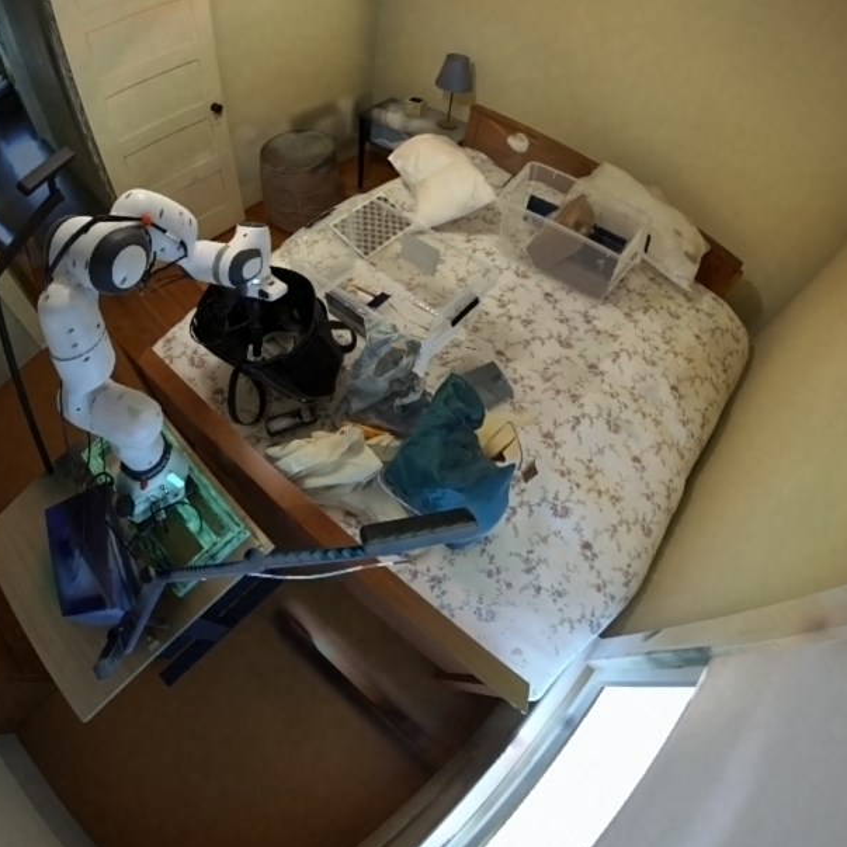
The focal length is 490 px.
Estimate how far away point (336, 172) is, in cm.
240.4
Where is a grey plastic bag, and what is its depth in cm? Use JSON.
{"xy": [382, 378], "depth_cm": 115.7}
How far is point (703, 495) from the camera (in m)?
1.465
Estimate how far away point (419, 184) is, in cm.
168.7
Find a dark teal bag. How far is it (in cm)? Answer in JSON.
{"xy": [471, 476], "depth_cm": 100.6}
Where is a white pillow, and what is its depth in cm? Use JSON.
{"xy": [451, 176], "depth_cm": 157.7}
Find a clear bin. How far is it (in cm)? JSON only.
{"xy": [545, 236], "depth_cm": 150.1}
